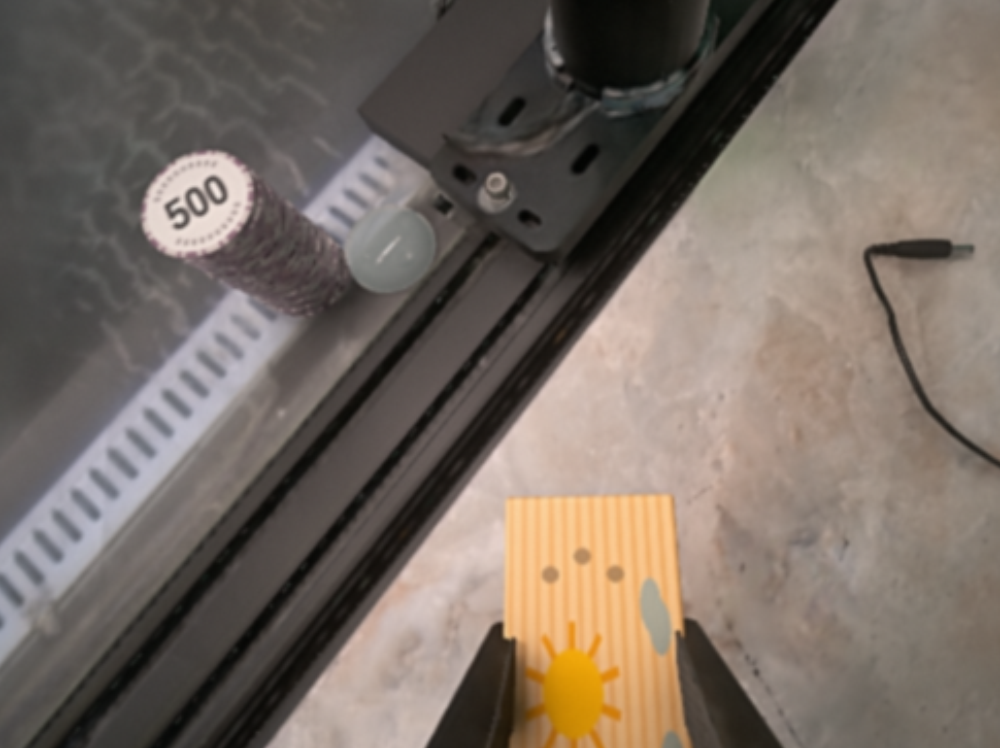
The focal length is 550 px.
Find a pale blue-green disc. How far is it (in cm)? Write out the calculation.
Location: (392, 250)
Endpoints: (356, 281), (421, 216)
Apparent span = √((421 − 356)² + (281 − 216)²) = 92 px
Physical span ≈ 4.0 cm
Distance = focal length × physical span / apparent span = 550 × 4.0 / 92 = 23.9 cm
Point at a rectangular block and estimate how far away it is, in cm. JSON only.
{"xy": [607, 701], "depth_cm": 8.3}
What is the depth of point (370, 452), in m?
0.232
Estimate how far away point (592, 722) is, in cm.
8.2
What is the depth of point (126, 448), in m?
0.240
